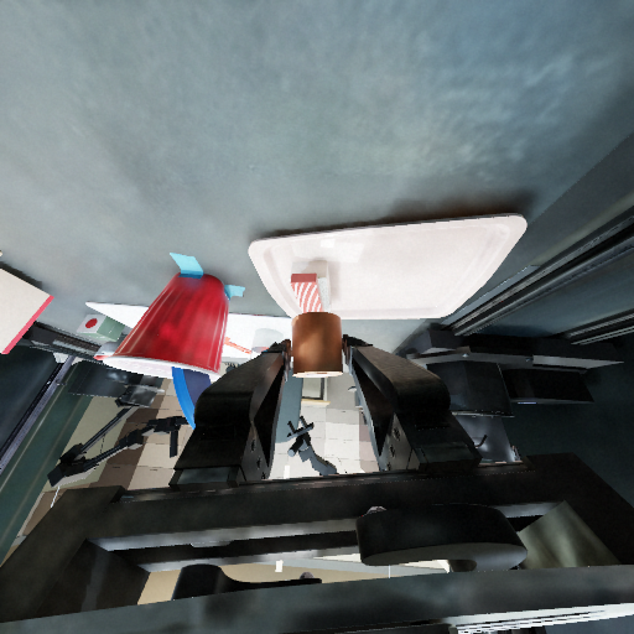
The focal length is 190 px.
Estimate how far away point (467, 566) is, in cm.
4.7
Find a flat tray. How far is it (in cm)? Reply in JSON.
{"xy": [375, 289], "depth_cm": 22.5}
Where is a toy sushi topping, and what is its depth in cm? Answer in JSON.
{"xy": [307, 290], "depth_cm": 18.1}
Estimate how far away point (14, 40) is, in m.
0.086
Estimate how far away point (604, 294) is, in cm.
21.1
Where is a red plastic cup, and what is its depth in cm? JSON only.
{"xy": [181, 325], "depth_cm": 18.4}
